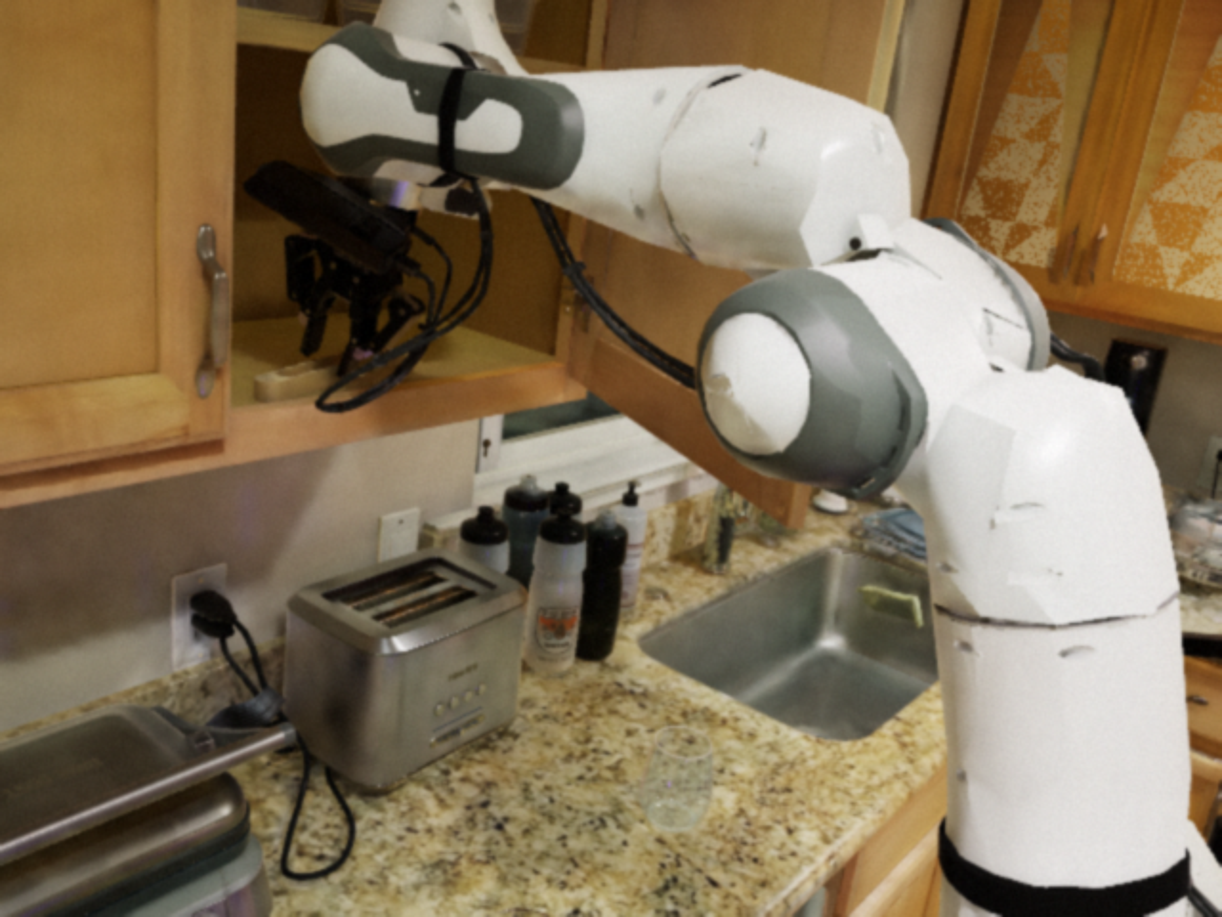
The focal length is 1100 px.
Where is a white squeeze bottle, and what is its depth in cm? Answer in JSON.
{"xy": [562, 625], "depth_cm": 153.6}
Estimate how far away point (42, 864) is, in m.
0.896
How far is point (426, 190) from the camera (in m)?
0.885
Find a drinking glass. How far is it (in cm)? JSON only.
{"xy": [686, 793], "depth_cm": 121.9}
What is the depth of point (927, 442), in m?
0.512
